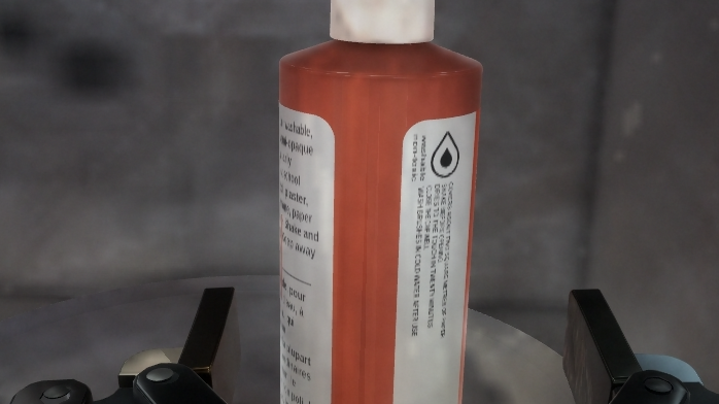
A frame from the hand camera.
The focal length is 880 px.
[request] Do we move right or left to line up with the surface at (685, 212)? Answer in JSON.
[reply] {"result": "right"}
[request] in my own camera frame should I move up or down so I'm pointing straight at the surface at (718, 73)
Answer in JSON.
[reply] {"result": "up"}
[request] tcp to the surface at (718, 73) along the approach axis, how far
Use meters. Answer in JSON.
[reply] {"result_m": 0.080}
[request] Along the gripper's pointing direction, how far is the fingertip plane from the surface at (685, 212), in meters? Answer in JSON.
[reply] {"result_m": 0.086}
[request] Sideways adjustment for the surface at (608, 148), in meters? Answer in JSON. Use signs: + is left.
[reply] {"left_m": -0.102}
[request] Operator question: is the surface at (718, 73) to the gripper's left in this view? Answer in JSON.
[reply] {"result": false}
